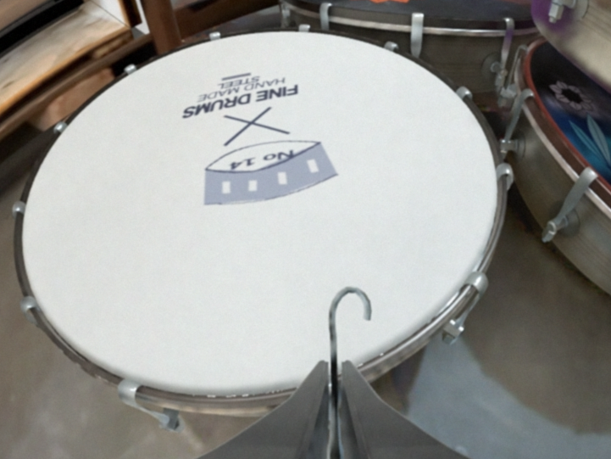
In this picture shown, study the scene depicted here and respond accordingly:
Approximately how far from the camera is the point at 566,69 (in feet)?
1.106

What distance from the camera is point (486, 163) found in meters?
0.258

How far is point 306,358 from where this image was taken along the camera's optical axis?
7.12 inches

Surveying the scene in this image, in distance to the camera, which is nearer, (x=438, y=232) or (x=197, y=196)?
(x=438, y=232)

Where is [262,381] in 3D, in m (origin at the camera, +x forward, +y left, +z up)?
(0.175, 0.021, -0.071)

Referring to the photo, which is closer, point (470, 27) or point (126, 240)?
point (126, 240)

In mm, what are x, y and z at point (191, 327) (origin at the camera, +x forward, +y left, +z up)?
(194, 59, -49)

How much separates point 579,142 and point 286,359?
0.287 metres

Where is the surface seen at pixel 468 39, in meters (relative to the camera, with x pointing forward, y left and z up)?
(0.362, -0.168, 0.207)

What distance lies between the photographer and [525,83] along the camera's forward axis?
0.314 metres

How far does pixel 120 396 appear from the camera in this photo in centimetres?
16.9

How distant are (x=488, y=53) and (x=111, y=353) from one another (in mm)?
446

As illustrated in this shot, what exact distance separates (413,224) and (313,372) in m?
0.152

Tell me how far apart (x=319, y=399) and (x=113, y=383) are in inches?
5.89

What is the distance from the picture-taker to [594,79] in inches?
9.38

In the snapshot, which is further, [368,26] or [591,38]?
[368,26]

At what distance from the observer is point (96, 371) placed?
17.7 centimetres

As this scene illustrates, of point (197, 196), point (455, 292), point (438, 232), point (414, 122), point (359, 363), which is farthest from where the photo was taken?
point (414, 122)

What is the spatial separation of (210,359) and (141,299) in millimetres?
56

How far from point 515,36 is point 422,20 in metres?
0.126

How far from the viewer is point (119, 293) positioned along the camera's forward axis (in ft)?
0.681

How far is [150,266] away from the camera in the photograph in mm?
218

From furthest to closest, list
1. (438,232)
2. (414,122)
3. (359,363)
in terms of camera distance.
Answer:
(414,122) > (438,232) > (359,363)
